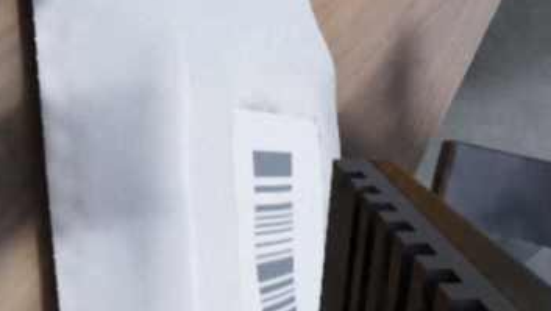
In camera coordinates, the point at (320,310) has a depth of 76 millimetres.
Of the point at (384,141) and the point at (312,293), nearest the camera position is the point at (312,293).
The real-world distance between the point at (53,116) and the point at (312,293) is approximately 75 millimetres.
